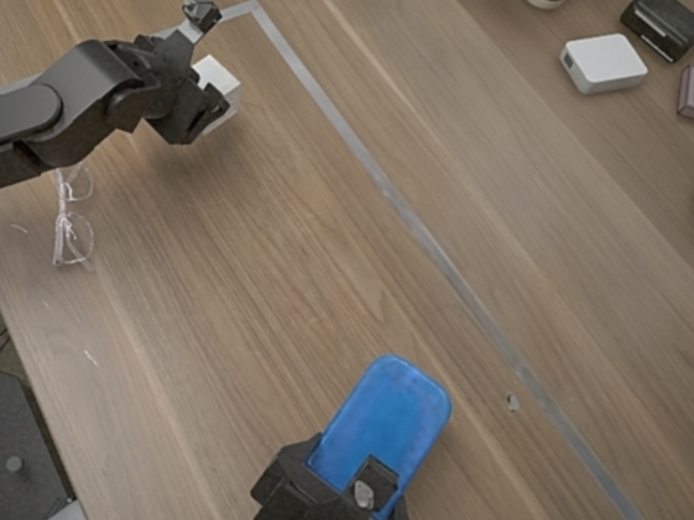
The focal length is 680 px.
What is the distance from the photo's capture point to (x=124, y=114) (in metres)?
0.576

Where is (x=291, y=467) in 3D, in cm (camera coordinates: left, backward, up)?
(4.5, -53.4, -16.3)

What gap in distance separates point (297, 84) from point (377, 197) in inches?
7.49

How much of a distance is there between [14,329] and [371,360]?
0.386 m

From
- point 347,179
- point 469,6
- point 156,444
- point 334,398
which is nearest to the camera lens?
point 156,444

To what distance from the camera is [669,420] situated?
79.1cm

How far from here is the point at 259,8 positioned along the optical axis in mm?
926

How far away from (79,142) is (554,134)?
2.031 ft

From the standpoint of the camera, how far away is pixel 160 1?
2.946ft

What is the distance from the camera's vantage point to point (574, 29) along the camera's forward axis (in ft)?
3.520

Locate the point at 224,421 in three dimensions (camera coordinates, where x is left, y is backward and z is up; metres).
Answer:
(0.127, -0.686, -0.166)

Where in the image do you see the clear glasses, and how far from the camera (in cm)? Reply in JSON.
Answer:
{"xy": [67, 250], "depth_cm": 69.8}

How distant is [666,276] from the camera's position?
86.9 centimetres

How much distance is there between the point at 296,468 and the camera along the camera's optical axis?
0.535m

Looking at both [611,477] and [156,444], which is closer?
[156,444]

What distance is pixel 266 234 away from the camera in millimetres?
784

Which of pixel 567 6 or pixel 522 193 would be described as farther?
pixel 567 6

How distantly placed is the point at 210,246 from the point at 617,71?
2.092 feet
